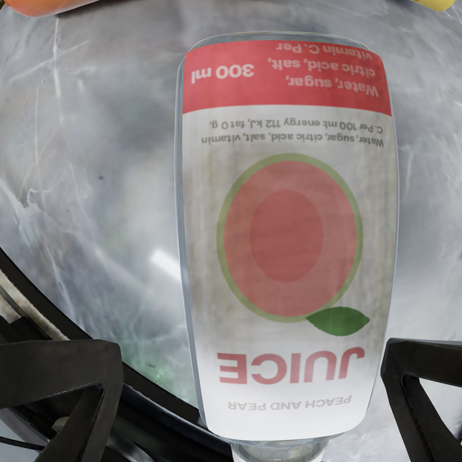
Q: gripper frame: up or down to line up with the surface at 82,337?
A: down
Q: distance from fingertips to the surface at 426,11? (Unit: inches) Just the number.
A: 7.5
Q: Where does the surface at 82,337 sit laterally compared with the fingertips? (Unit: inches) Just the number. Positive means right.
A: -3.7
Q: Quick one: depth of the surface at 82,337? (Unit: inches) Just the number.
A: 5.0
